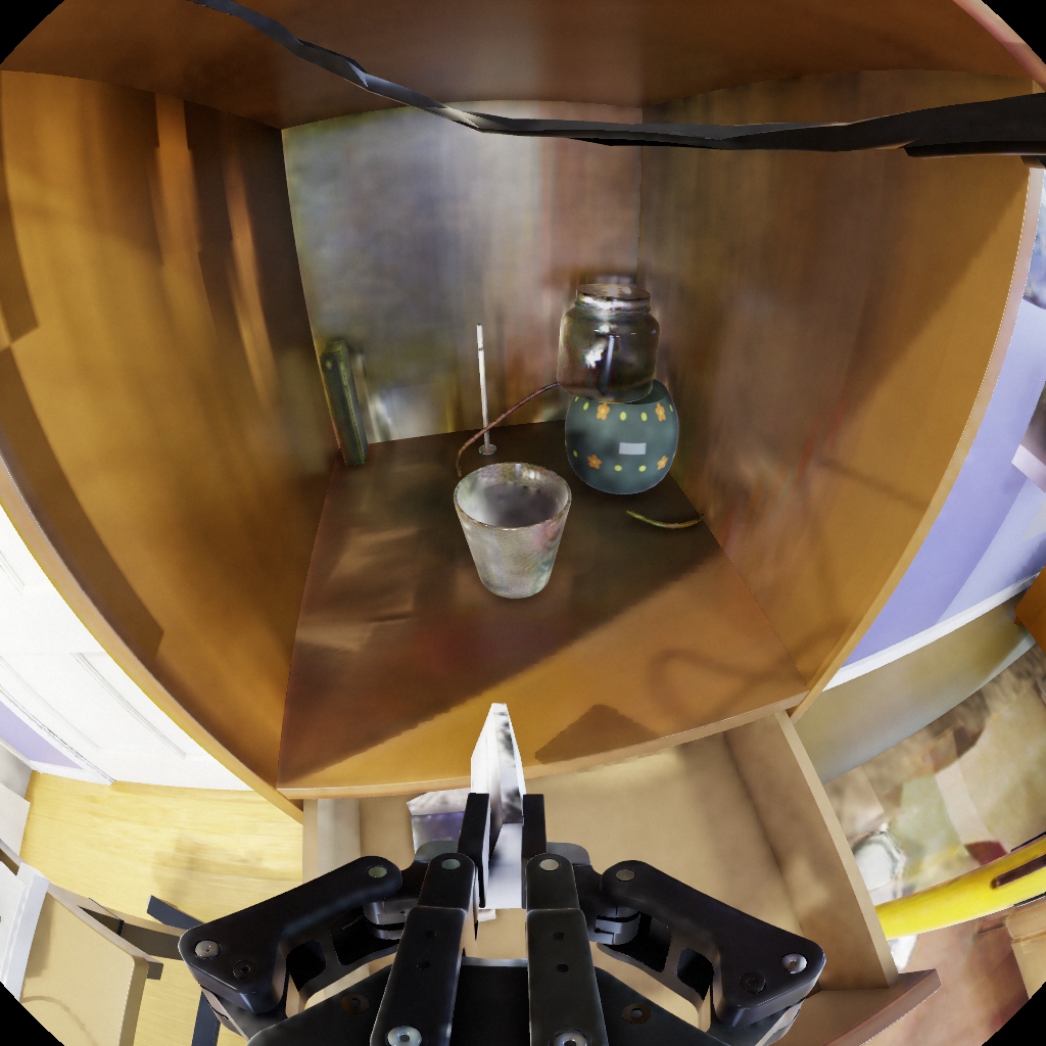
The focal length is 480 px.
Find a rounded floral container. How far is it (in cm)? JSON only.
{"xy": [625, 466], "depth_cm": 38.5}
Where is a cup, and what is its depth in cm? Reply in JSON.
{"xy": [529, 508], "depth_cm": 34.7}
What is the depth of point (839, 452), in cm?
22.3
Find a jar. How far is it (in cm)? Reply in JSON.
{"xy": [600, 368], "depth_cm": 34.7}
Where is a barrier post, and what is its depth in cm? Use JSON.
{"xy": [891, 920], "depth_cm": 35.9}
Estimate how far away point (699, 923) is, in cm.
7.1
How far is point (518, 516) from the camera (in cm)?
35.4
